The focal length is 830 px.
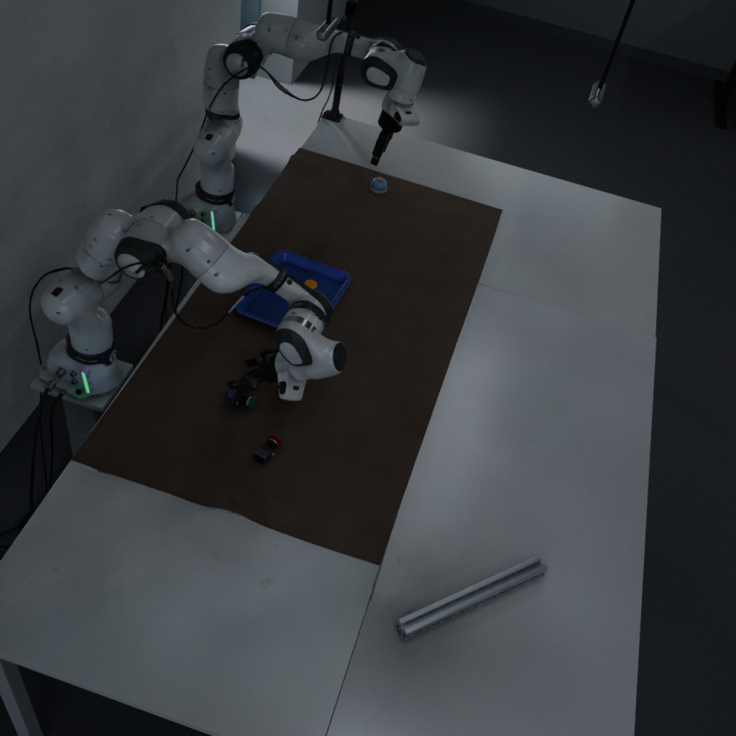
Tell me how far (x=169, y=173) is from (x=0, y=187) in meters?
1.234

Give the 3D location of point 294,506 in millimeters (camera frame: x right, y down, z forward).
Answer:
(-181, 339, 2028)

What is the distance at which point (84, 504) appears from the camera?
1.947m

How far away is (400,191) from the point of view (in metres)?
3.037

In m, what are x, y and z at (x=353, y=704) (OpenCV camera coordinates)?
(-0.029, 0.700, 1.720)

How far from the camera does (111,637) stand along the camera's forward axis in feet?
5.711

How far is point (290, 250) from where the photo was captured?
8.853 ft

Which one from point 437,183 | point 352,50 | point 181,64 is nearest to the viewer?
point 352,50

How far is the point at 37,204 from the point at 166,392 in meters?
0.878

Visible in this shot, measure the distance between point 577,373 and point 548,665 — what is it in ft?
3.141

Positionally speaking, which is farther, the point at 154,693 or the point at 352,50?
the point at 352,50

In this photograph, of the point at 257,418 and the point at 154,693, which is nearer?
the point at 154,693

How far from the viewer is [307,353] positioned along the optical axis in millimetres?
1925

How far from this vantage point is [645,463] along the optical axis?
2.300m

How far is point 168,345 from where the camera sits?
2.333 metres

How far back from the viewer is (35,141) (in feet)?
8.233

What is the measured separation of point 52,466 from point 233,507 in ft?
2.250
